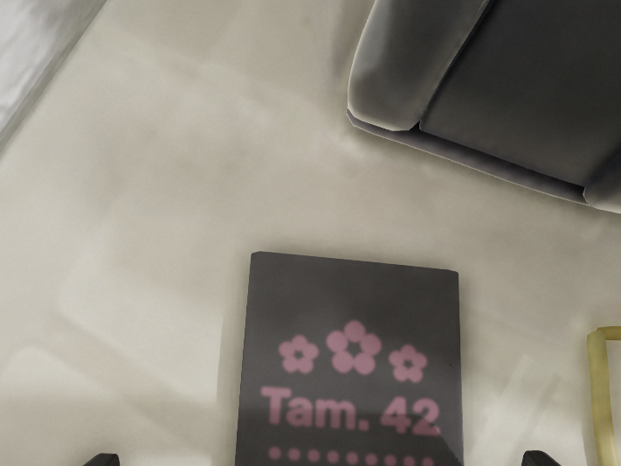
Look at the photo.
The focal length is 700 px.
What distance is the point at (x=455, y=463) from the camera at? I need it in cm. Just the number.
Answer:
12
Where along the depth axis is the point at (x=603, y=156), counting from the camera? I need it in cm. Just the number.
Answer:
11
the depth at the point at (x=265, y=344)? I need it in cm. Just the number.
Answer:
12
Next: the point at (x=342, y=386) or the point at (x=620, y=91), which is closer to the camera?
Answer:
point at (x=620, y=91)
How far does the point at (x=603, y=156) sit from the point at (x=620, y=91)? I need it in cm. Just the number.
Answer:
2
